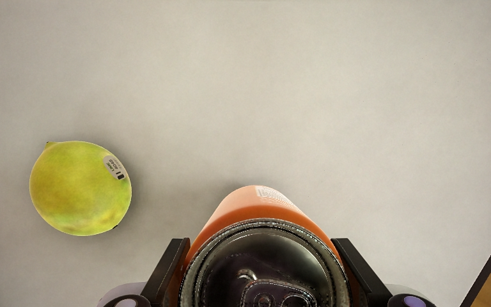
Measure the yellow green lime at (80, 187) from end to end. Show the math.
True size: about 5.7 cm
Edge pixels: (80, 141), (80, 236)
Apparent size = 236 - 141 = 95 px
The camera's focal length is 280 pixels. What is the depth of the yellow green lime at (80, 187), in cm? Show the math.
Depth = focal length * true size / apparent size = 280 * 5.7 / 95 = 16.8 cm
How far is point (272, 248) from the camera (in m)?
0.09
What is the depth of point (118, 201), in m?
0.17
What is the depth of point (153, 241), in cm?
20.4
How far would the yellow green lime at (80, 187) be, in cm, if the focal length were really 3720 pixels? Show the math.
Depth = focal length * true size / apparent size = 3720 * 5.7 / 95 = 223.2 cm
